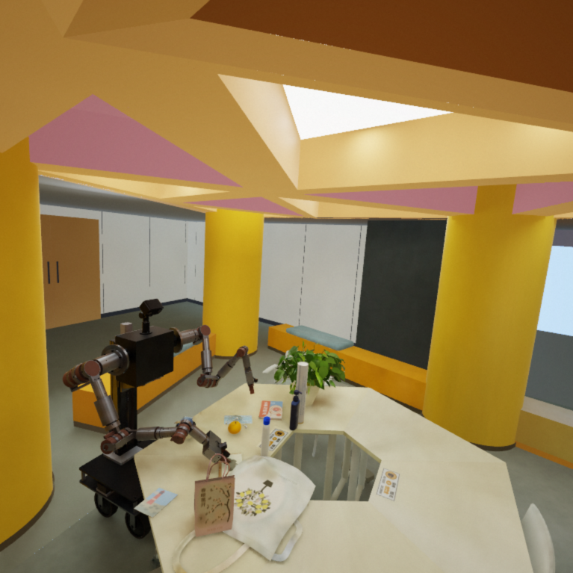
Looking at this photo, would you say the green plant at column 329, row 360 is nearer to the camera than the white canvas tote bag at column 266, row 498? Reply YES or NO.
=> NO
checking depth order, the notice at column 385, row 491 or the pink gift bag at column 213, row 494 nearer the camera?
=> the pink gift bag
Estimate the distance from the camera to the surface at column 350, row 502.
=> 1.42 meters
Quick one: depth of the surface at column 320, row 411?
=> 2.17 meters
